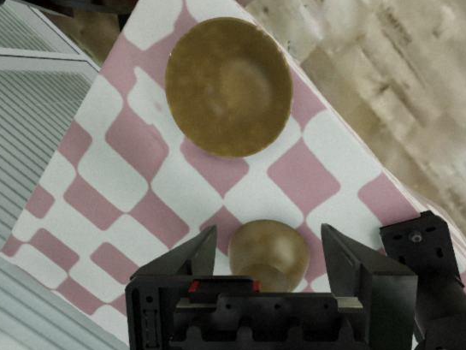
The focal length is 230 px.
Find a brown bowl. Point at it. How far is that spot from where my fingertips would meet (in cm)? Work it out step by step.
Where the fingertips would meet: at (269, 239), depth ≈ 19.2 cm
Brown bowl: at (236, 83), depth ≈ 25.3 cm
Ahead = object depth − fingertip depth = 25.3 − 19.2 = 6.1 cm
Right of the fingertips ≈ -3.5 cm
Down from the fingertips ≈ -15.3 cm
Distance = √(ahead² + right² + down²) = √(6.1² + (-3.5)² + (-15.3)²) = 16.8 cm
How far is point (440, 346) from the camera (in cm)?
20.8
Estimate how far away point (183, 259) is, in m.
0.129
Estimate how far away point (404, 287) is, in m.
0.113
